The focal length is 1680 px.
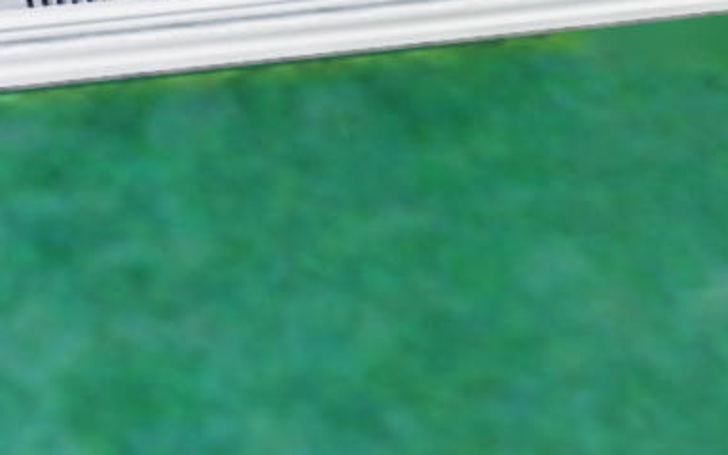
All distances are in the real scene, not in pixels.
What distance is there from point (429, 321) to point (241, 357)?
1.17 inches

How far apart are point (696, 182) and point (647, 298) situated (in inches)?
1.07

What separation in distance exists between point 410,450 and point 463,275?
1.36 inches

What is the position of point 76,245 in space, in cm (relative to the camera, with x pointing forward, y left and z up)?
(26.6, 4.6, -0.3)

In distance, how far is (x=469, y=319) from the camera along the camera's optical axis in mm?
259

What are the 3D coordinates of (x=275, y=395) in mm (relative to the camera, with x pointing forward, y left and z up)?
(248, 13, -25)

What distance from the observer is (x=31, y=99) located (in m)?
0.288

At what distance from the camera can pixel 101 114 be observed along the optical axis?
11.26 inches

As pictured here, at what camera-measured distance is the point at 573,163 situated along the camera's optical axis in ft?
0.926

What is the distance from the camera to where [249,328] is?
10.10 inches

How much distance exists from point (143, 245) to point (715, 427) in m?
0.093

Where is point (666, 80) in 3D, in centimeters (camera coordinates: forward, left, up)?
(29.6, -5.2, 2.5)

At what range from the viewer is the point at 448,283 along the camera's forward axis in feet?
0.866

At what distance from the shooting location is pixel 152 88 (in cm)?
29.1

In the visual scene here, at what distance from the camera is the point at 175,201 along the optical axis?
27.3 cm

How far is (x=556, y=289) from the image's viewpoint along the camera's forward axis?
0.264 m
